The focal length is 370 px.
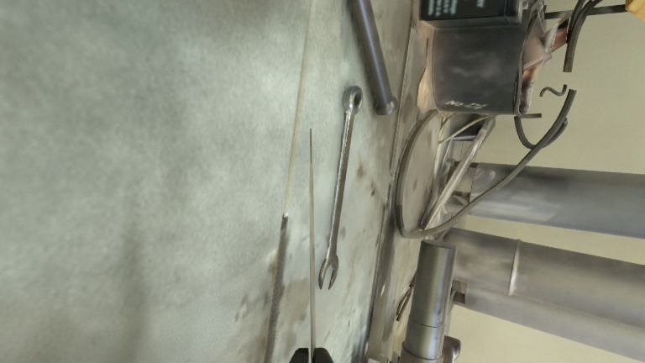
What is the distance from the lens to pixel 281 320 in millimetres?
268

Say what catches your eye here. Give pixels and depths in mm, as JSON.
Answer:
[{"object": "knife", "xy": [312, 222], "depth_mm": 88}, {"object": "tall grey metal cylinder", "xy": [616, 302], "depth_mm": 513}, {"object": "grey cable", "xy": [558, 128], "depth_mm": 497}]

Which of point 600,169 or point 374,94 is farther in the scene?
point 600,169

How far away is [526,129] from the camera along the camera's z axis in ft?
3.134

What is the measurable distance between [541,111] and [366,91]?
2.618 feet

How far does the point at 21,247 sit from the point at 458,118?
59.8 centimetres

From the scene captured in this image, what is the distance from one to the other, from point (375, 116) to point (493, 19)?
0.168 meters

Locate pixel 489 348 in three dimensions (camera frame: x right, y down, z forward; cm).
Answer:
(44.1, 44.1, 98.8)

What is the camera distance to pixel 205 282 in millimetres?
199

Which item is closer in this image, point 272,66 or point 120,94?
point 120,94

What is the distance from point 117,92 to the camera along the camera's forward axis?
0.145 meters

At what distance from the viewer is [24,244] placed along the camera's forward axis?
0.412ft

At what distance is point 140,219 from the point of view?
0.529ft

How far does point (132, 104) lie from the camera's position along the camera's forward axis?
151mm

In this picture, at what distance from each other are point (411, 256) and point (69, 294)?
0.456 meters

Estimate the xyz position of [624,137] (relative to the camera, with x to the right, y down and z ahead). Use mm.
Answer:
(691, -101, 855)

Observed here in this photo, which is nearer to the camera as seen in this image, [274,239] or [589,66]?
[274,239]

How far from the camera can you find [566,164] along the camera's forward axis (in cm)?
91.0
